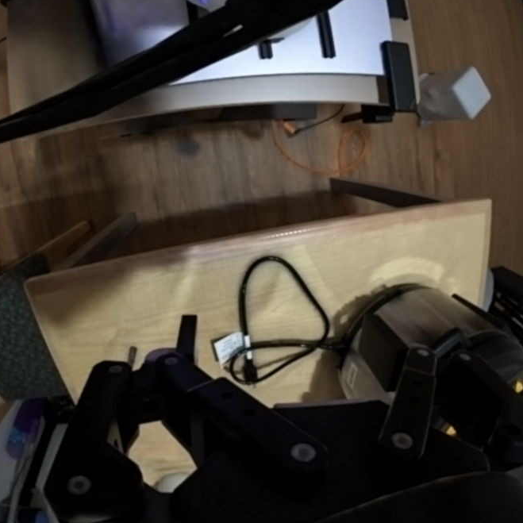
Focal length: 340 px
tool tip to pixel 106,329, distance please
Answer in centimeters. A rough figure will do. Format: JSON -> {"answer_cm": 45}
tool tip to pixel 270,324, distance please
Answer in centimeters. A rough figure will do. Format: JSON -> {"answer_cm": 41}
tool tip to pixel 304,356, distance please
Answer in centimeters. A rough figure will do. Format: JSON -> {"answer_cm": 45}
